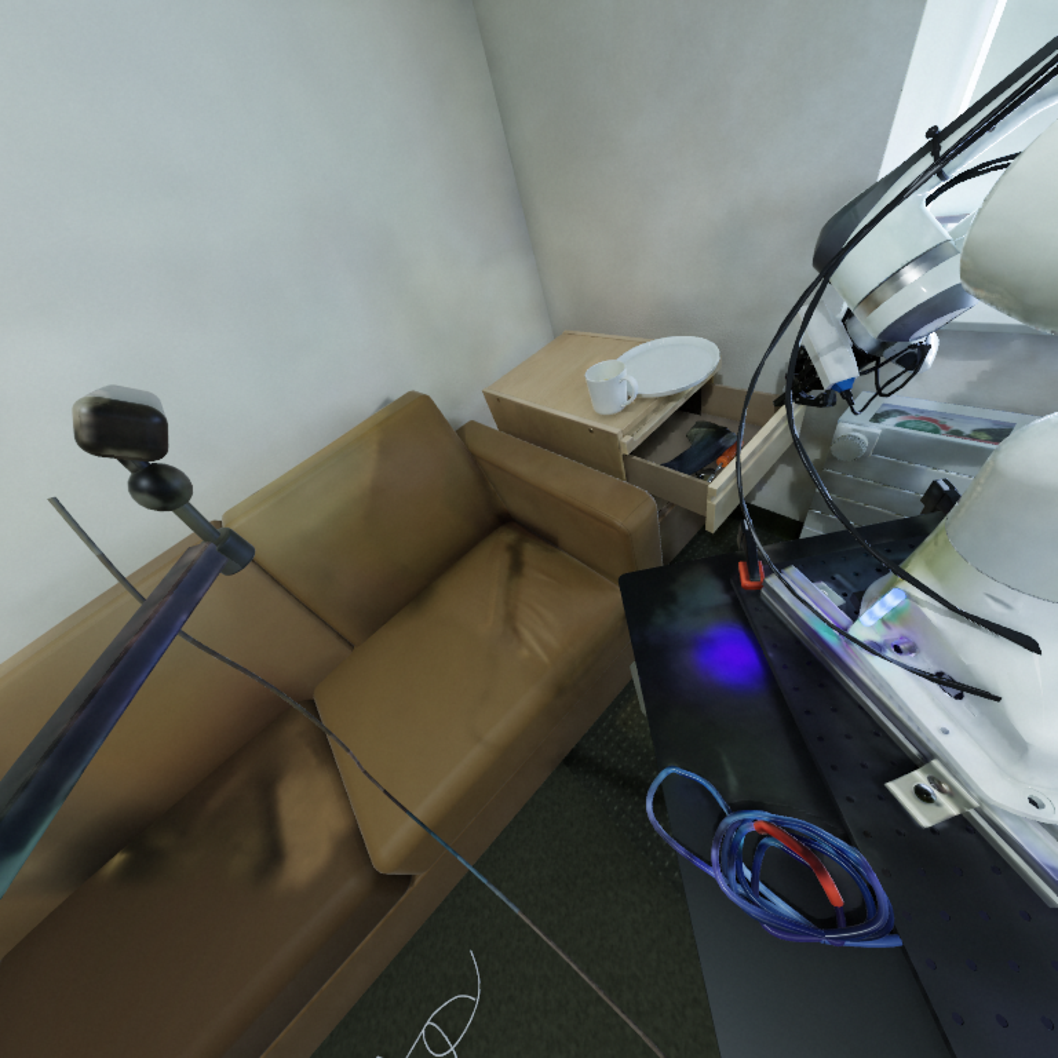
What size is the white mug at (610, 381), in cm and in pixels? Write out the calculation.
Actual span ≈ 12.3 cm
Edge pixels: (603, 361), (620, 410)
Span in the image = √((620 - 603)² + (410 - 361)²) = 52 px
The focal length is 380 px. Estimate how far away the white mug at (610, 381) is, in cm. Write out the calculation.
Depth = focal length · actual span / span in the image = 380 · 12.3 / 52 = 89.9 cm
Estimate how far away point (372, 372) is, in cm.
114.5
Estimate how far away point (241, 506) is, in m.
0.892
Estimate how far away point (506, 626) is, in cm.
91.5
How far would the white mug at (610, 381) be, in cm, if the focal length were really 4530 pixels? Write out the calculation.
Depth = focal length · actual span / span in the image = 4530 · 12.3 / 52 = 1071.5 cm
